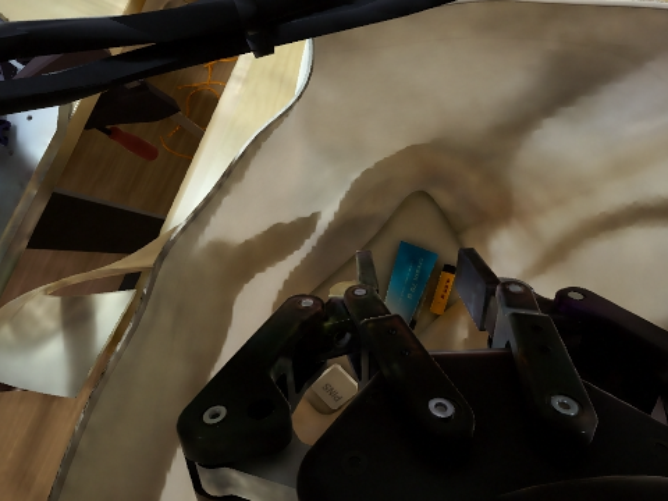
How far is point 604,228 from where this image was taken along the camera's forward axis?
0.562 ft

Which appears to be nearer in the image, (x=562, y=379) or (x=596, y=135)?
(x=562, y=379)

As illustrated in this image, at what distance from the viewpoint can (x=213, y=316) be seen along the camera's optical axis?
183 mm

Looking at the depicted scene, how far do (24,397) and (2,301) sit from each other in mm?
329

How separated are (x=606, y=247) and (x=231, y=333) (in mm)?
223

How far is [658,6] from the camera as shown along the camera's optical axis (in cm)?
9.1

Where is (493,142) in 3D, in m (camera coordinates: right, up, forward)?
(0.088, 0.059, 0.186)

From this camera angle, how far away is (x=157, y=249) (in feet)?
0.568

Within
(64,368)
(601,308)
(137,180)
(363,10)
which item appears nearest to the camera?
(363,10)

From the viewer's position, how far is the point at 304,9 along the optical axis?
0.211 ft

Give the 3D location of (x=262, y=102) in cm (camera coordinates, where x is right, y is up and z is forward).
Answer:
(-8.9, 19.0, 45.9)

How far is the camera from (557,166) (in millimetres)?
173

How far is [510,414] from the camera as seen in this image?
76 mm

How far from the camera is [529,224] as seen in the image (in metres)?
0.255

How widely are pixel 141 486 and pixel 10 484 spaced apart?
5.362 ft

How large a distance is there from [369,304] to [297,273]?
22.6cm

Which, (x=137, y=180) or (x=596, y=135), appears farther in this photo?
(x=137, y=180)
